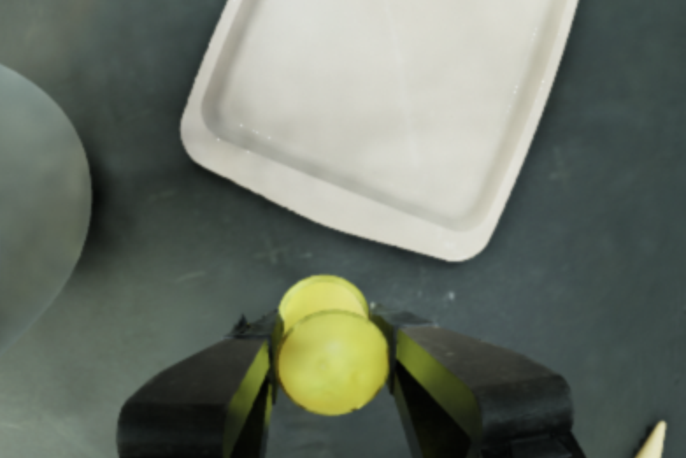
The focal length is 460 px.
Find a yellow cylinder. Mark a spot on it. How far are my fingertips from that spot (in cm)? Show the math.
Where the fingertips would meet: pixel (325, 313), depth: about 15.1 cm
Yellow cylinder: pixel (325, 355), depth: about 12.0 cm
Ahead = object depth - fingertip depth = 12.0 - 15.1 = -3.1 cm
Right of the fingertips: about 0.0 cm
Down from the fingertips: about 0.8 cm
Total distance = sqrt(ahead^2 + right^2 + down^2) = sqrt((-3.1)^2 + 0.0^2 + 0.8^2) = 3.2 cm
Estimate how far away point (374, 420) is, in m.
0.24
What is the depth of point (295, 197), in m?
0.19
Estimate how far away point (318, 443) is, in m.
0.24
